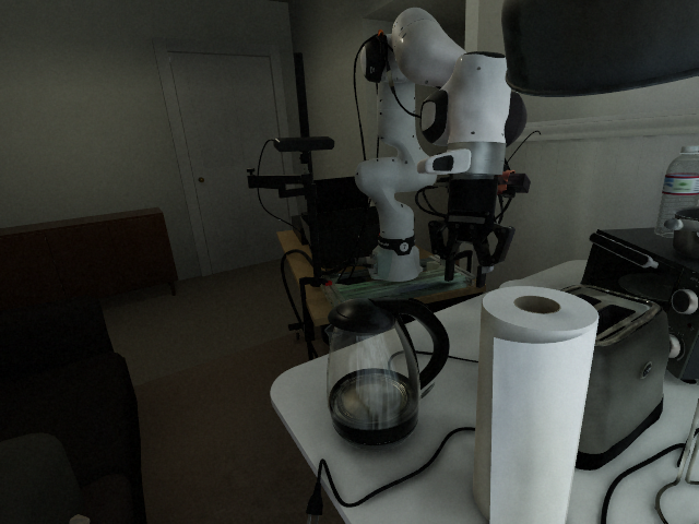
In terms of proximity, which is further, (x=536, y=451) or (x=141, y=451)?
(x=141, y=451)

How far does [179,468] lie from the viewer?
1.472 meters

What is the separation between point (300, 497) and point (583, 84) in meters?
1.501

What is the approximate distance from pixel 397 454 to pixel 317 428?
142 mm

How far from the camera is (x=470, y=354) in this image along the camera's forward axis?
0.795 meters

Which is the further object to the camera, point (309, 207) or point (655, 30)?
point (309, 207)

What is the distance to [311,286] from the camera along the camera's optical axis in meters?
1.354

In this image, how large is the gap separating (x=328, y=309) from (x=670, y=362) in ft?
2.695

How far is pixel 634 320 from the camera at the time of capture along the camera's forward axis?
538mm

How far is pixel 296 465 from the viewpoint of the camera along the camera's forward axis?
1447mm

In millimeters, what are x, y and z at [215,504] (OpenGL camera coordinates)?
(-480, -872, -1311)

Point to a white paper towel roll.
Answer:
[523, 409]

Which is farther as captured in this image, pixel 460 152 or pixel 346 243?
pixel 346 243

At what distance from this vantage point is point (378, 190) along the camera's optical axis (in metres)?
1.107

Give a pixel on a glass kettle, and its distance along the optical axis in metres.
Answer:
(380,352), 0.523 metres

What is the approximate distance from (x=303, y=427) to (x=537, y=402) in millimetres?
405

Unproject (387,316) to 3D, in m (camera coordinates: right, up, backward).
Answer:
(0.057, -0.081, -0.550)

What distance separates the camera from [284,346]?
2.310m

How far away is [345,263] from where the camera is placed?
1.276 m
